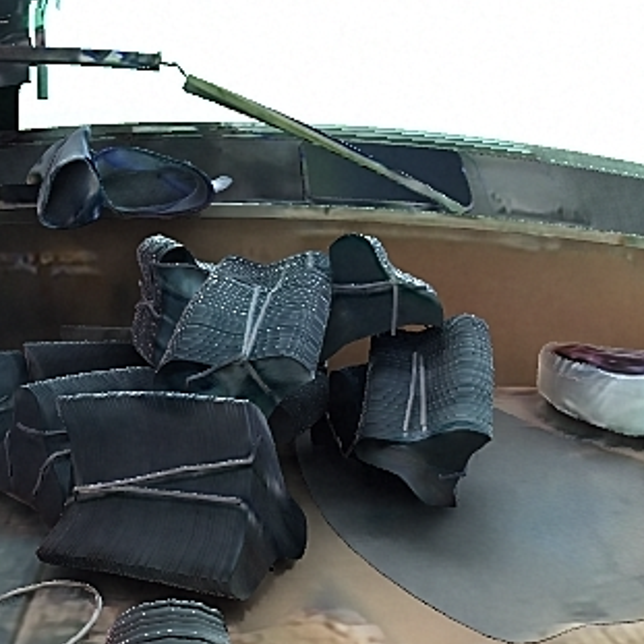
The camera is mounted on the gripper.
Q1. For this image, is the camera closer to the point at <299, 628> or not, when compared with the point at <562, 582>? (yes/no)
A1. Yes.

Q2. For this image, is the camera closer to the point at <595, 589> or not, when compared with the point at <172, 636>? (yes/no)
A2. No.

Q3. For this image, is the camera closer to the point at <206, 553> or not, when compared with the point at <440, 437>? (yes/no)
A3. Yes.

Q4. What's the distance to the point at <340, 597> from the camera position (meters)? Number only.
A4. 0.251

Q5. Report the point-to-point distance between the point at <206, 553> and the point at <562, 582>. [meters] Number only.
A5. 0.162

